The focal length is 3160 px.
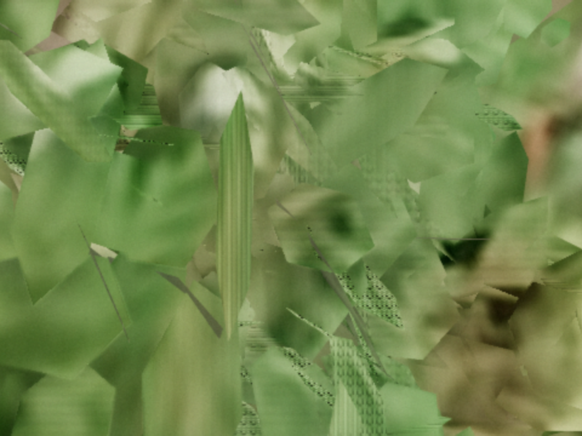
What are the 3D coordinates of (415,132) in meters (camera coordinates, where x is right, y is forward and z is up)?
(0.025, 0.633, 0.017)

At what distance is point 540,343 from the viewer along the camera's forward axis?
61.6 centimetres

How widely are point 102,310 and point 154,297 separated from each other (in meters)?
0.01

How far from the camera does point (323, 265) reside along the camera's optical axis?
574 mm

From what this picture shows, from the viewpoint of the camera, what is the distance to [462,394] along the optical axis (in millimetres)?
610

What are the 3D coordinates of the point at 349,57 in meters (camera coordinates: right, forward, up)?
(0.012, 0.642, 0.033)

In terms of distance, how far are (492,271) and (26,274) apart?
15.9 centimetres

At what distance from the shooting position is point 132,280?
51.4cm

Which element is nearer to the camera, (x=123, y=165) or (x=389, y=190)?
(x=123, y=165)

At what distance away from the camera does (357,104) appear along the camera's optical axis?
2.036ft

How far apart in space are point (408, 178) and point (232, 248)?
128 mm

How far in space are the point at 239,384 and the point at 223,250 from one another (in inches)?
1.17

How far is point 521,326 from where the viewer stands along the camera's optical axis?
2.030 ft

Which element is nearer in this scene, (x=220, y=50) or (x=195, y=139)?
(x=195, y=139)

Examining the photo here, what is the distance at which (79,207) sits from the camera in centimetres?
50.3

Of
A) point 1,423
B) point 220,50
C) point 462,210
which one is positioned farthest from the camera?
point 462,210

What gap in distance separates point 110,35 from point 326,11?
66 mm

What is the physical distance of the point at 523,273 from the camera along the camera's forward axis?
0.63 meters

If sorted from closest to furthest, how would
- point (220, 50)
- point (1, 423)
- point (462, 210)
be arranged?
point (1, 423)
point (220, 50)
point (462, 210)

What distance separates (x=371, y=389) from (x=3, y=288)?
0.296ft

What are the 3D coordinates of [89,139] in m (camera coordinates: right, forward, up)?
(-0.032, 0.498, 0.012)

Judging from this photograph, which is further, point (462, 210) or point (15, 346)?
point (462, 210)

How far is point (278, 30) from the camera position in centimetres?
60.3
